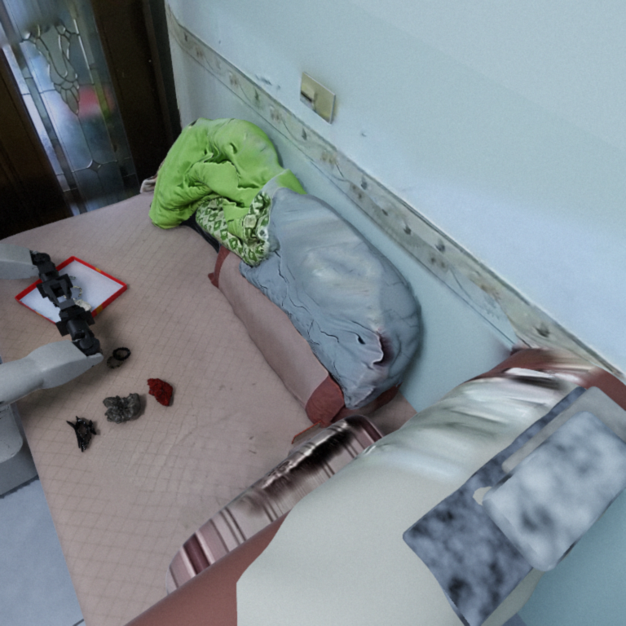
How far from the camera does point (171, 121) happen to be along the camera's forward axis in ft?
7.438

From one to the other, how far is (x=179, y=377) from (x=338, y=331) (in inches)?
23.73

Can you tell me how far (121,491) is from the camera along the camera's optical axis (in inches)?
47.39

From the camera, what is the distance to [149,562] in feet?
3.623

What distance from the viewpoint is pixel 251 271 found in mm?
1489

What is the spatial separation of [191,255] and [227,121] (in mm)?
548

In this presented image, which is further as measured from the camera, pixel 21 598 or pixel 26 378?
pixel 21 598

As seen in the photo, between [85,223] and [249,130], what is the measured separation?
88.3 centimetres

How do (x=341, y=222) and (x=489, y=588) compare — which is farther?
(x=341, y=222)

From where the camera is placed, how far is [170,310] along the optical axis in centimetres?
161.9

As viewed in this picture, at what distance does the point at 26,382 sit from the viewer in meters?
1.106

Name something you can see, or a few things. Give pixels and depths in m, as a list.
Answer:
- gray blue quilted blanket (305, 266): 1.204 m
- red scrunchie (161, 390): 1.372 m
- green quilt (201, 178): 1.628 m
- dark gray scrunchie (127, 406): 1.314 m

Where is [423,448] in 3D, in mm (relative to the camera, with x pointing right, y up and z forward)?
(193, -237, 752)

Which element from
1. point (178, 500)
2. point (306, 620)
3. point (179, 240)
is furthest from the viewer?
point (179, 240)

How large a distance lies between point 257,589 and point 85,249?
1.592m

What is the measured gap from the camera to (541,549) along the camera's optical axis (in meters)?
0.581

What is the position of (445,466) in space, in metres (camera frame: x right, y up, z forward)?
(0.218, -0.252, 0.706)

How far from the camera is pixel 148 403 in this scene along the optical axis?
1383 millimetres
